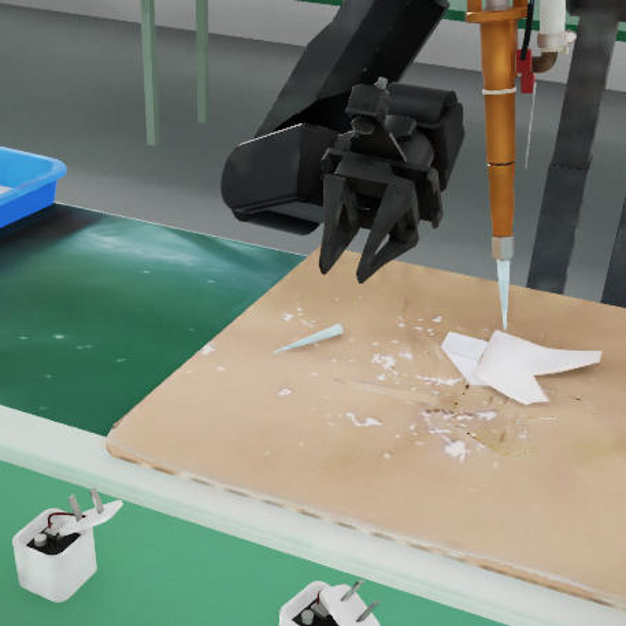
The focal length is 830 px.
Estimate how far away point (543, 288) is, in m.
1.048
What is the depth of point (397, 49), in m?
0.869
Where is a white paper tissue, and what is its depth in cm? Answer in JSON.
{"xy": [510, 360], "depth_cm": 66.3}
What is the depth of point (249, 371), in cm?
62.9
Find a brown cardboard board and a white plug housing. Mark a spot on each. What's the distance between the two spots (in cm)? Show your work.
Brown cardboard board: at (362, 410), depth ≈ 59.4 cm
White plug housing: at (56, 554), depth ≈ 42.9 cm
Offset in the image plane ≈ 17.0 cm
Depth offset = 59.4 - 42.9 = 16.5 cm
Straight-line distance = sqrt(offset in the image plane^2 + depth offset^2) = sqrt(17.0^2 + 16.5^2) = 23.7 cm
